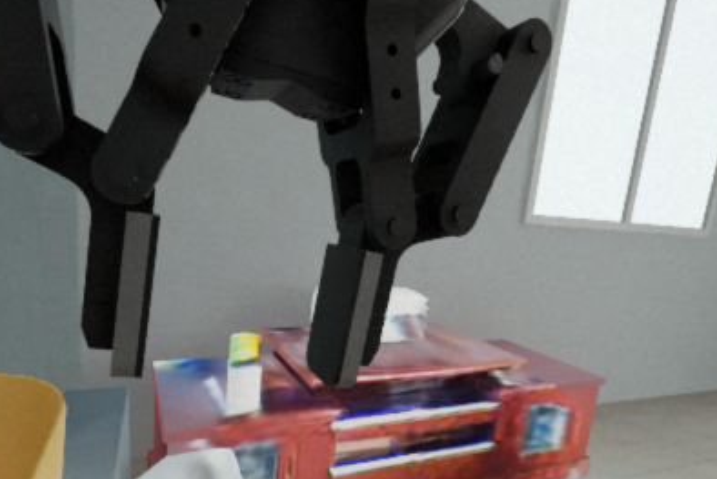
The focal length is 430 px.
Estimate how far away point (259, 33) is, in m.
0.09
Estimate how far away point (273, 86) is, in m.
0.10
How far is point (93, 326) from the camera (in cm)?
9.3
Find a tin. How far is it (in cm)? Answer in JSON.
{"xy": [250, 365], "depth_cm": 113.4}
